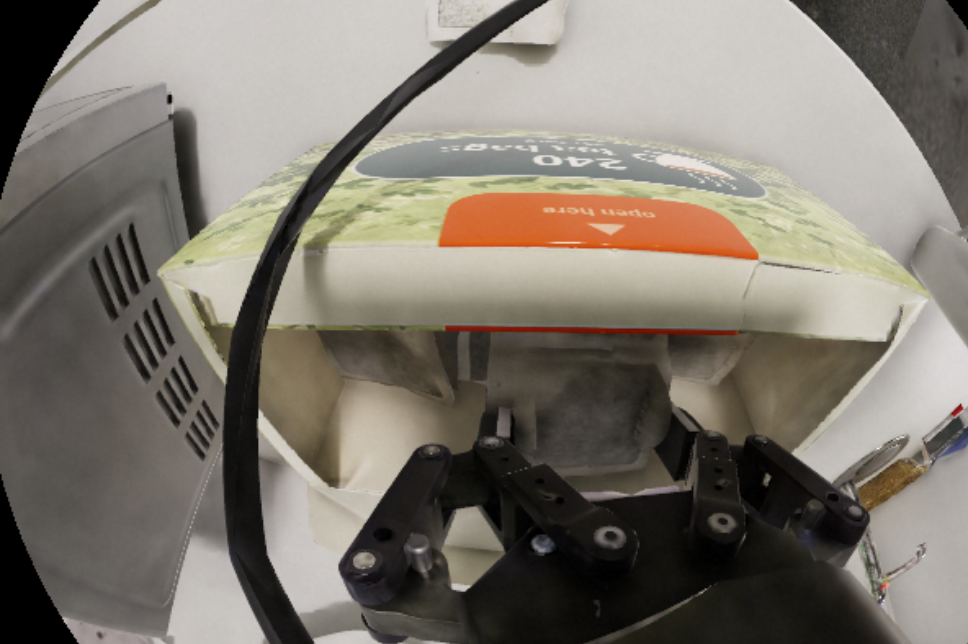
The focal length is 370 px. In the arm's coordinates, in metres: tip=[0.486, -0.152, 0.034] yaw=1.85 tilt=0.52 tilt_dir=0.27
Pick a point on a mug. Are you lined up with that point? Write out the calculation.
Mug: at (936, 250)
Spot straight below the gripper: (574, 369)
Error right in the picture ~ 0.301 m
Error up in the picture ~ 0.093 m
Picture right, in the arm's axes = (cos(yaw), sin(yaw)) = (cos(1.85), sin(1.85)) = (-0.276, 0.961)
Picture up, in the arm's axes = (-sin(yaw), cos(yaw)) = (-0.961, -0.276)
Move = error right * picture right + error up * picture up = 0.301 * (-0.276, 0.961) + 0.093 * (-0.961, -0.276) = (-0.172, 0.264) m
Goal = tip + move = (0.486, -0.152) + (-0.172, 0.264) = (0.314, 0.112) m
Length of the move = sqrt((-0.172)**2 + 0.264**2) = 0.315 m
Lined up (within 0.02 m)? 0.315 >= 0.02, so no
